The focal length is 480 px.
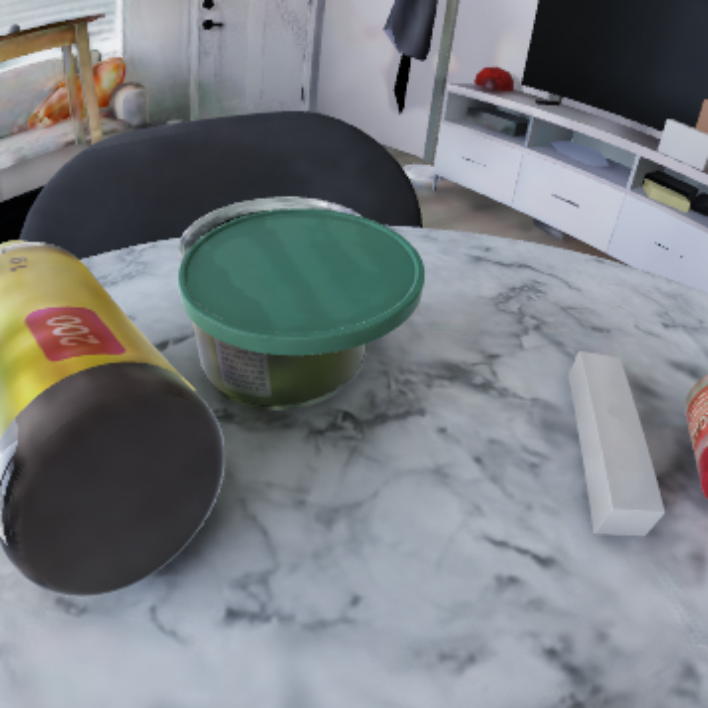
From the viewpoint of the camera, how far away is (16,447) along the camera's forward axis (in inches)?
3.64

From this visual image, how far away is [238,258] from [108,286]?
163mm

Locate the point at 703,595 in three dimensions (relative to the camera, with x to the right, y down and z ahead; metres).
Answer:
(0.127, 0.094, 0.129)

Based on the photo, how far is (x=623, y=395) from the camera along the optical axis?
19.2 centimetres

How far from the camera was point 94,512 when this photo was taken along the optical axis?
0.364ft

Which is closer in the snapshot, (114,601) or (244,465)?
(114,601)

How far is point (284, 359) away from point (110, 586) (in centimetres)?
10.7

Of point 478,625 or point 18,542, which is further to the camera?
point 478,625

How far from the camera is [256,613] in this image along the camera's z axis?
0.14 meters

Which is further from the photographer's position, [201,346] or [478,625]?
[201,346]

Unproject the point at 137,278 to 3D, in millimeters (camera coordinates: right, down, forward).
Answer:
(-142, -47, 288)

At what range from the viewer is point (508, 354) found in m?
0.24

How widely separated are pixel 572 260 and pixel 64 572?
0.36 metres

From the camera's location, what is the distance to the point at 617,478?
0.511ft

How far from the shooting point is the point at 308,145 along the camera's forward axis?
1.302 feet

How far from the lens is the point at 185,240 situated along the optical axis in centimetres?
19.6

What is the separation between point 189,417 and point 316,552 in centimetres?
6.6
